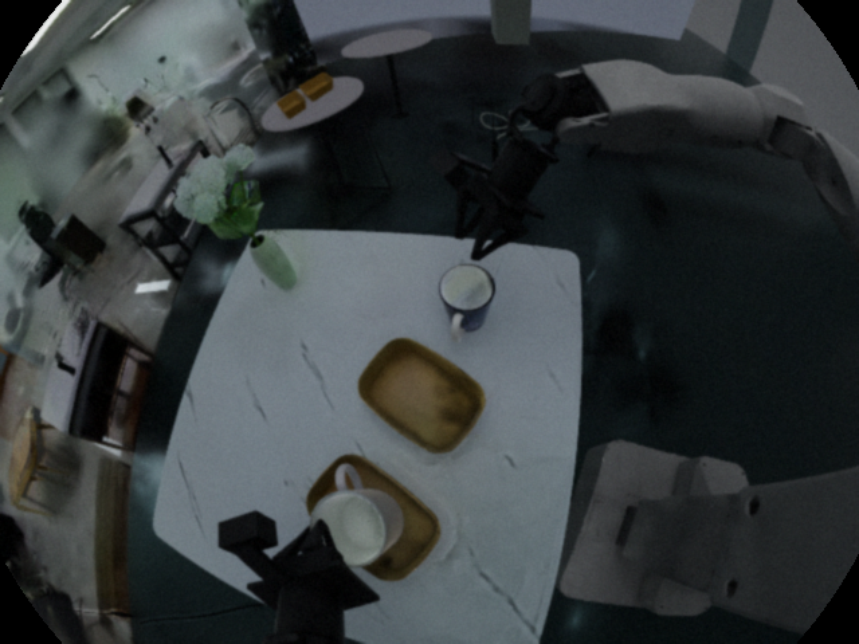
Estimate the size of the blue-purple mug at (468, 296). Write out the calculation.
Physical size ≈ 9.9 cm
Edges: (460, 264), (477, 328)
Size in pixels = √((477 - 460)² + (328 - 264)²) = 66 px
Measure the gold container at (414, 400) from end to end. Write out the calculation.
Physical size ≈ 17.5 cm
Edges: (372, 358), (470, 431)
Size in pixels = √((470 - 372)² + (431 - 358)²) = 122 px
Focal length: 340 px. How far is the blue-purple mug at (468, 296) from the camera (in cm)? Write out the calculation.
Depth = focal length · physical size / size in pixels = 340 · 9.9 / 66 = 51.0 cm
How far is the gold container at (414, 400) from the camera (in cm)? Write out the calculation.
Depth = focal length · physical size / size in pixels = 340 · 17.5 / 122 = 48.8 cm
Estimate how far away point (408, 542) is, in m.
0.38
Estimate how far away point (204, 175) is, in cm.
36.6
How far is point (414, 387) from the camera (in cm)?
49.4
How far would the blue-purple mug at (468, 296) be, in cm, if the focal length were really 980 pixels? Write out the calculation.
Depth = focal length · physical size / size in pixels = 980 · 9.9 / 66 = 147.0 cm
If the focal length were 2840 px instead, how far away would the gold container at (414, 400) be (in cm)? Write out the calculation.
Depth = focal length · physical size / size in pixels = 2840 · 17.5 / 122 = 407.4 cm
